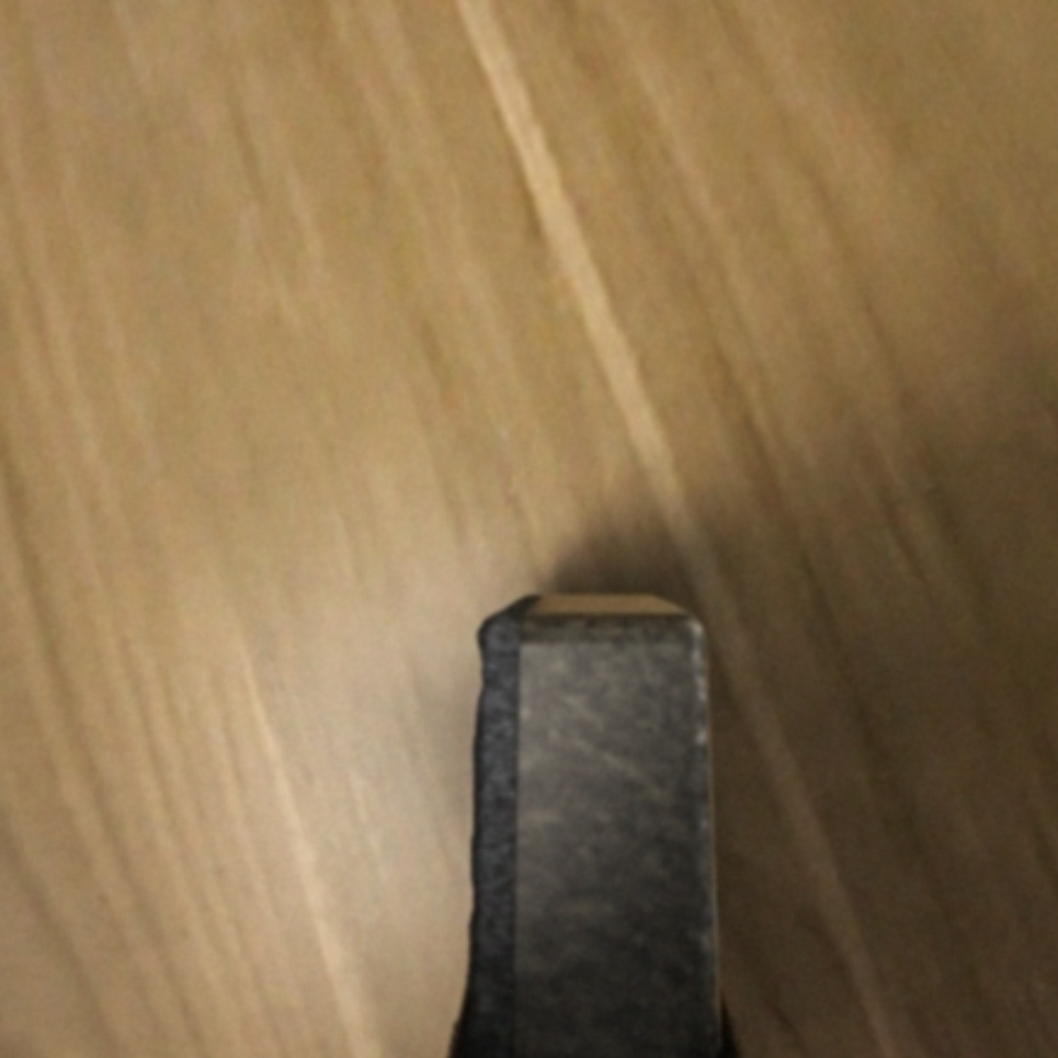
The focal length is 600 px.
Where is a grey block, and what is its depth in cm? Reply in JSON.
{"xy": [552, 986], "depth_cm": 6.9}
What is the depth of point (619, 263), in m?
0.154
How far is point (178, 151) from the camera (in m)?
0.160
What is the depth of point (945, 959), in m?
0.128
